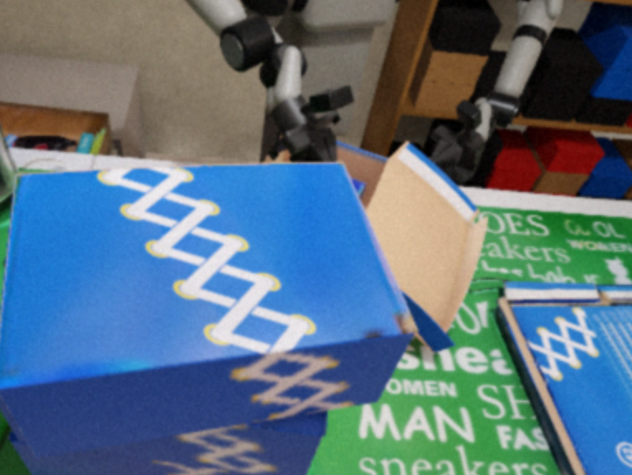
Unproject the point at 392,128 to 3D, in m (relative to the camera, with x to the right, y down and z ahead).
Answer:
(0.300, -0.425, 2.239)

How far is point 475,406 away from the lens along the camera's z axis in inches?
32.37

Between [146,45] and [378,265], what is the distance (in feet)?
6.909

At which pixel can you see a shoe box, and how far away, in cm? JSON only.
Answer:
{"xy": [126, 300], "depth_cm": 41.7}

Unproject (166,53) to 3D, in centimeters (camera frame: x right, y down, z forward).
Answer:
(-62.6, -75.8, 231.6)

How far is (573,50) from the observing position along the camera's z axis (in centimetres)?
222.4

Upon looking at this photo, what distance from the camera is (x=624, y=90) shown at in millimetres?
2232

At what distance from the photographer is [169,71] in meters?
2.373

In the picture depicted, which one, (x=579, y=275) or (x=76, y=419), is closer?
(x=76, y=419)

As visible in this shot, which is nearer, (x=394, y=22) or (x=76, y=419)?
(x=76, y=419)

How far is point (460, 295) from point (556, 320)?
0.185m

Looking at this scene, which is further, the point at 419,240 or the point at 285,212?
the point at 419,240

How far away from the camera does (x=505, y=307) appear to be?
3.063 feet

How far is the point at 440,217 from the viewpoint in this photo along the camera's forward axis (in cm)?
101.0

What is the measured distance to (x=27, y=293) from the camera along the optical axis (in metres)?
0.405

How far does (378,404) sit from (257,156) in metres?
2.069

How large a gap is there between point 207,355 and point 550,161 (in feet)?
7.805

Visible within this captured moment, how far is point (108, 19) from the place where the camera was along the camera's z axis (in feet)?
7.198
